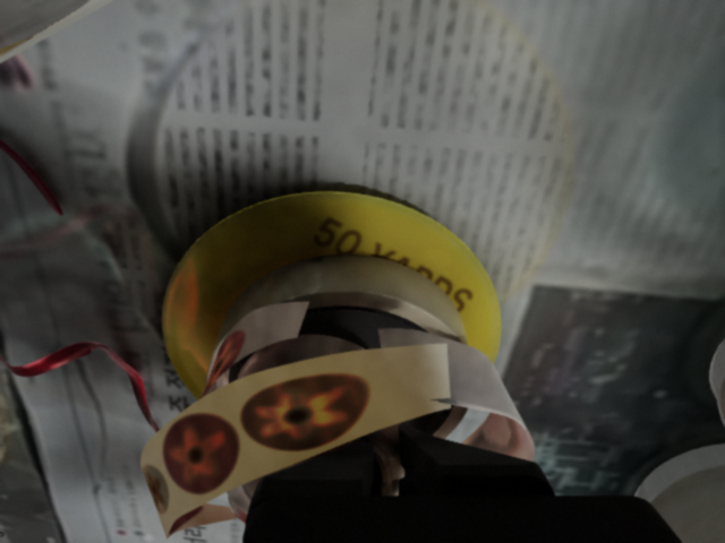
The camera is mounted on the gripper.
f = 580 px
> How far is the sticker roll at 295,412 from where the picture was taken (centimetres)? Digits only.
13.6
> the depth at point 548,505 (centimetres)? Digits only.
9.8
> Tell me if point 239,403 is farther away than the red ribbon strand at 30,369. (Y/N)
N
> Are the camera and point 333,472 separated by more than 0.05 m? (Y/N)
Y
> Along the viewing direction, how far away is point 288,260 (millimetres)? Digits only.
188
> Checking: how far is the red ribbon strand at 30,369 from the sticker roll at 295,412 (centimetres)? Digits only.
11.4
